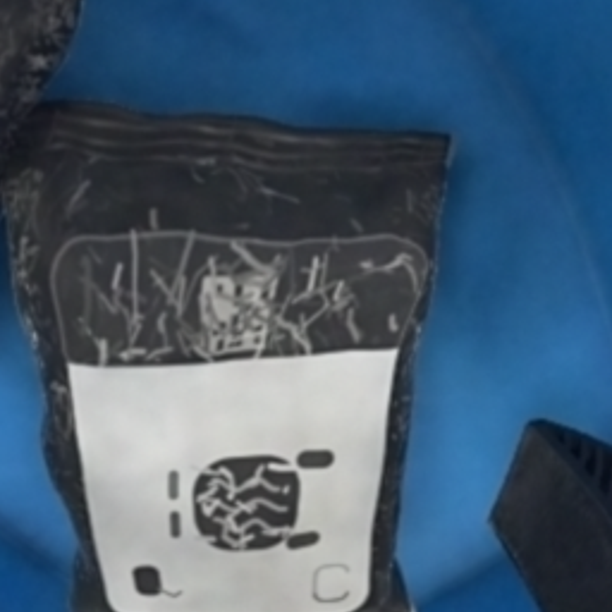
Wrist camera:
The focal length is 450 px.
Query: I want to know how far the spot at pixel column 192, row 70 is from the camera.
(A) 0.13 meters (B) 0.07 meters
Result: B
Query: Find the depth of the black packet located at column 144, row 235.
(A) 0.53 meters (B) 0.13 meters (C) 0.06 meters (D) 0.26 meters
Result: C
Query: How far away from the viewer does the spot at pixel column 127, row 433 sit?
(A) 0.07 meters (B) 0.13 meters
Result: A
Query: From where this photo was taken, how far away is the spot at pixel column 233, row 355?
(A) 0.12 meters (B) 0.07 meters (C) 0.22 meters
Result: B
Query: I want to know how far the spot at pixel column 49, row 283 is from the camera.
(A) 0.06 meters (B) 0.03 meters (C) 0.12 meters
Result: A
Query: Is the spot at pixel column 467, row 187 less than 0.18 meters out from the lens?
(A) Yes (B) No
Result: A
Query: Is the spot at pixel column 534, row 429 in excess of 0.04 meters from the lens?
(A) No (B) Yes
Result: B
Query: how far away is the spot at pixel column 467, row 187 from the black packet located at column 144, row 235
(A) 0.07 meters (B) 0.04 meters
Result: A
